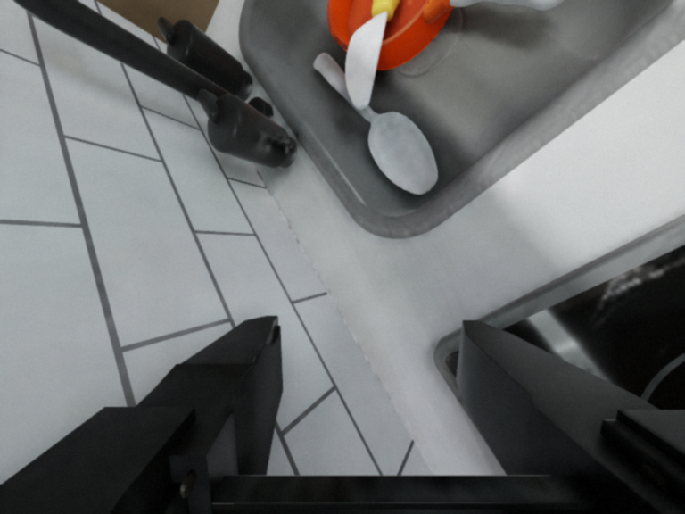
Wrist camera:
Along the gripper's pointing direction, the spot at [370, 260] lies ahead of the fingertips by 7.9cm.
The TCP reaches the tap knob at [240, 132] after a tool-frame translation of 6.4cm to the left, 8.7cm up and 7.5cm forward.
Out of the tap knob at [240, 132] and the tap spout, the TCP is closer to the tap knob.
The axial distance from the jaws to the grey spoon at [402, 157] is 12.2cm.
